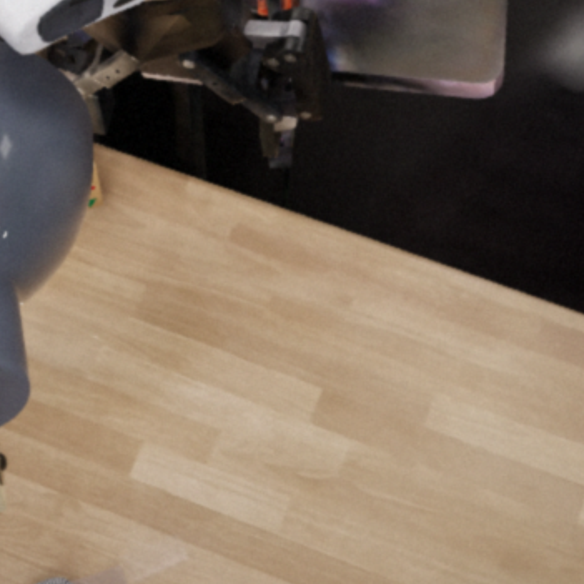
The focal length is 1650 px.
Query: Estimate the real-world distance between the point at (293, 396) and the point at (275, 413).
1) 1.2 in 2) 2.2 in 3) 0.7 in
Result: 3
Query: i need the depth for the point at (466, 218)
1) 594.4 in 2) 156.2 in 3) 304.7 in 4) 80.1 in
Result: 4
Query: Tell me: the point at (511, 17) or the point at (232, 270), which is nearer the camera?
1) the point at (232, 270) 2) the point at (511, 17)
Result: 1
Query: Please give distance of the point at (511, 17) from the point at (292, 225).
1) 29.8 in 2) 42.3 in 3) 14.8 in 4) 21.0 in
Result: 2
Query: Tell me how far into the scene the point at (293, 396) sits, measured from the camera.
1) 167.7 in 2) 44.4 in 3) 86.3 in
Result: 2
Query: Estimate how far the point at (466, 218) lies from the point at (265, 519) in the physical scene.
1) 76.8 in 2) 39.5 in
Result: 2
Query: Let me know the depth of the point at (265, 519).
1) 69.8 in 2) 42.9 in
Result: 2
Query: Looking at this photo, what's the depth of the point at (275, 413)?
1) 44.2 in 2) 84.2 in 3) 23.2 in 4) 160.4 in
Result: 1
